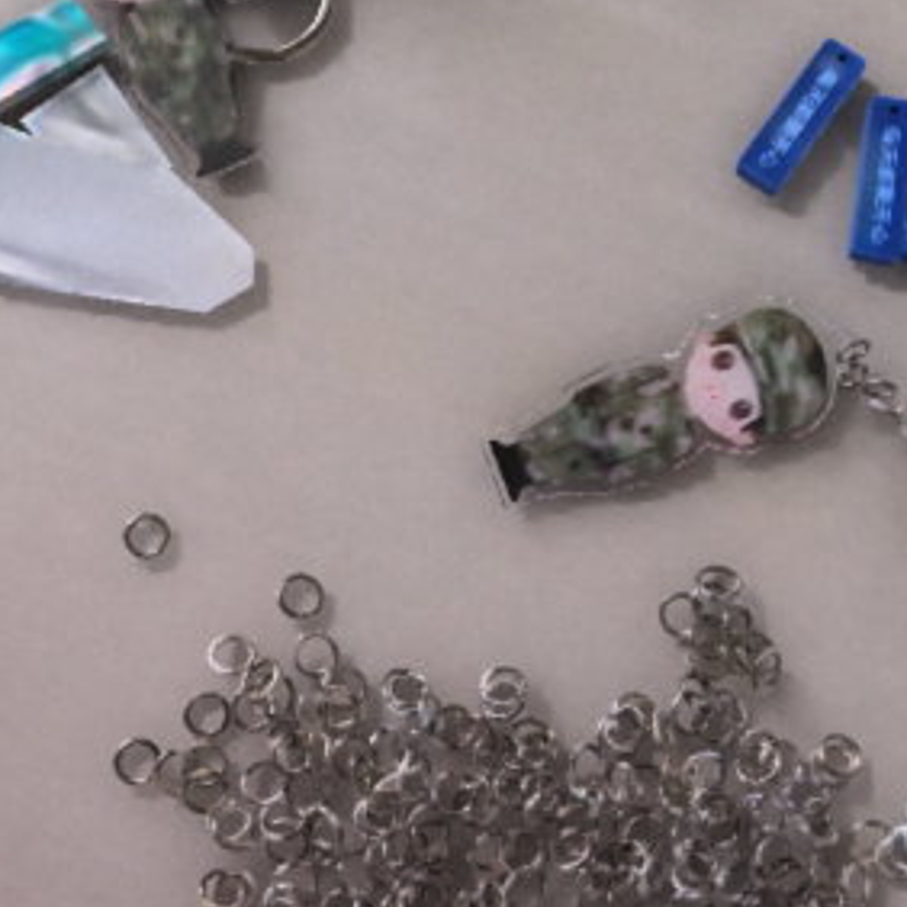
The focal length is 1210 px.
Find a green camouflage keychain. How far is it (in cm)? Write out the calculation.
Location: (728, 387)
Edges: (505, 487), (820, 347)
Size in the image = sqrt((820 - 505)**2 + (487 - 347)**2) = 345 px
Actual size ~ 5.7 cm
Distance = focal length * actual size / size in the image = 1210 * 5.7 / 345 = 20.0 cm
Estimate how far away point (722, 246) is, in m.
0.21
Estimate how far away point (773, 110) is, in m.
0.21
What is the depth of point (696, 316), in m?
0.21
